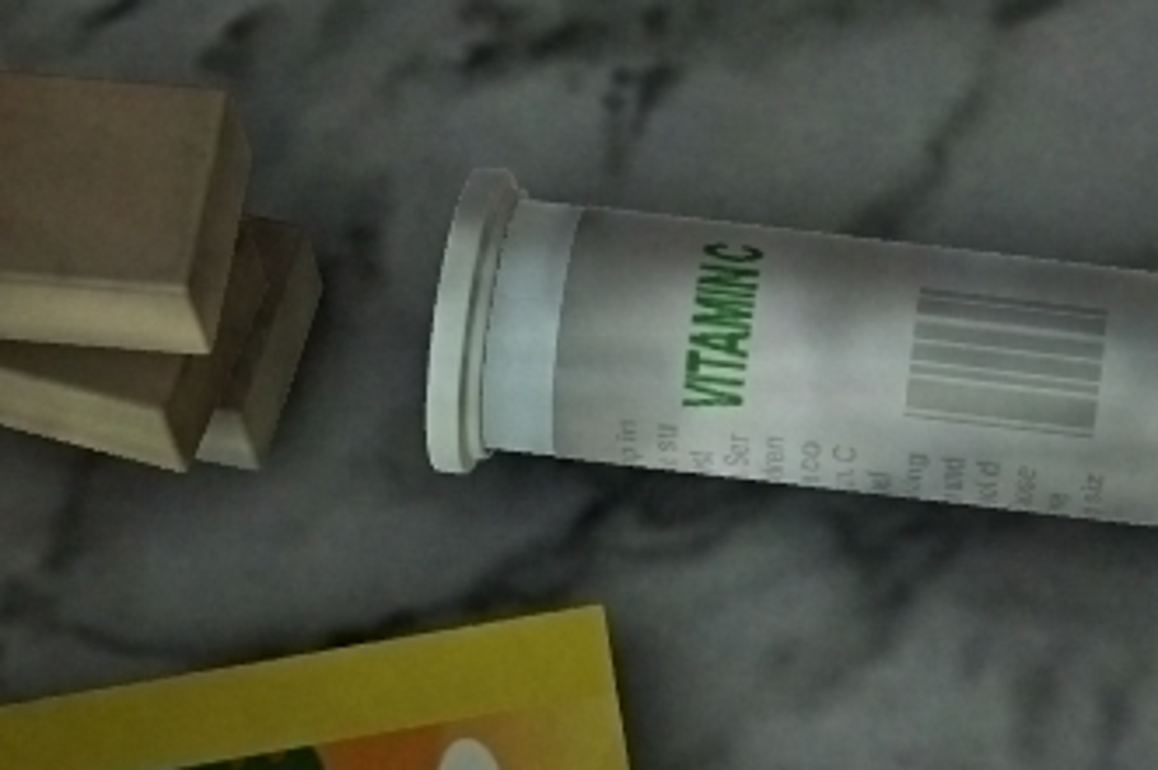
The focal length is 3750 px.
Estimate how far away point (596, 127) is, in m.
0.450
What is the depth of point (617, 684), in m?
0.417
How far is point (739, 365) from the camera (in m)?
0.404
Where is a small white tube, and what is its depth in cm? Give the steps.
Pixel: (995, 404)
Endpoints: (844, 489), (873, 238)
Size in the image = √((873 - 844)² + (489 - 238)²) = 253 px
True size ≈ 2.8 cm
Depth = focal length × true size / size in the image = 3750 × 2.8 / 253 = 41.5 cm
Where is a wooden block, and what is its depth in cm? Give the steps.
Pixel: (295, 274)
Endpoints: (240, 468), (288, 220)
Size in the image = √((288 - 240)² + (468 - 220)²) = 253 px
True size ≈ 2.8 cm
Depth = focal length × true size / size in the image = 3750 × 2.8 / 253 = 41.5 cm
